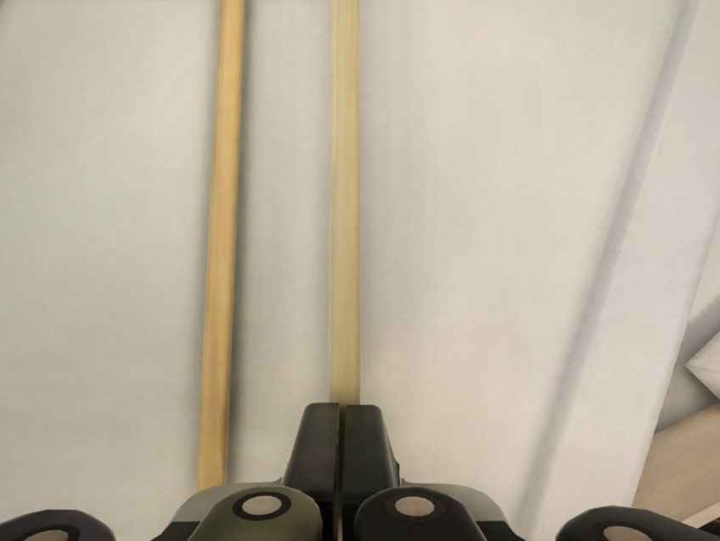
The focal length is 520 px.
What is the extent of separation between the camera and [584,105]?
0.130 metres

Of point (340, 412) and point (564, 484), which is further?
point (564, 484)

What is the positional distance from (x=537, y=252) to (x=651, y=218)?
0.090 feet

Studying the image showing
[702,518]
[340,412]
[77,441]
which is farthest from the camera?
[702,518]

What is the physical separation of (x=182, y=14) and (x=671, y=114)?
0.120 meters

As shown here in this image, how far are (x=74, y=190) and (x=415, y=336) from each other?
8.6 cm

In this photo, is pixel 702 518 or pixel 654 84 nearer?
pixel 654 84

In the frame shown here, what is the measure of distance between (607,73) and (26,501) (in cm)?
16.9

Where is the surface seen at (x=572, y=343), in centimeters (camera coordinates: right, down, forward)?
(5.1, 1.7, 12.6)

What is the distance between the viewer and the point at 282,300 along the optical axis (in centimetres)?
12.2

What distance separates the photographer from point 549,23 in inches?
5.15

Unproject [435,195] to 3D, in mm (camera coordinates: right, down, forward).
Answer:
(18, -18, 126)

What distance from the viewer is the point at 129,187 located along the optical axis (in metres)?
0.122

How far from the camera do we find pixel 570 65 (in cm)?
13.0

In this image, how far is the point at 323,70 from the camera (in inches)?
4.97

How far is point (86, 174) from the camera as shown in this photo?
4.76 inches

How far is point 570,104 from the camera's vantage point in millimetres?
130
